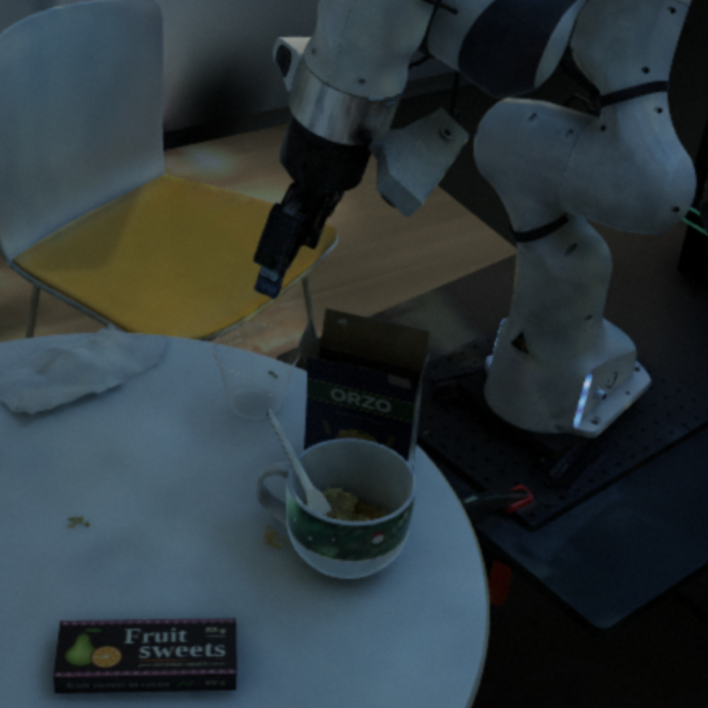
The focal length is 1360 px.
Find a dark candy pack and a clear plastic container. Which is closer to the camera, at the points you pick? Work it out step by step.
Dark candy pack: pixel (149, 668), depth ≈ 115.7 cm
Clear plastic container: pixel (265, 353), depth ≈ 149.0 cm
Compare the depths: 115.7 < 149.0
Closer to the camera: dark candy pack
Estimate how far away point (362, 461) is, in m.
1.316
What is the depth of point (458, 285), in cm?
199.8
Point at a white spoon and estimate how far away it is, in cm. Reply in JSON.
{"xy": [312, 500], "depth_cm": 129.6}
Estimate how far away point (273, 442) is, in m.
1.435
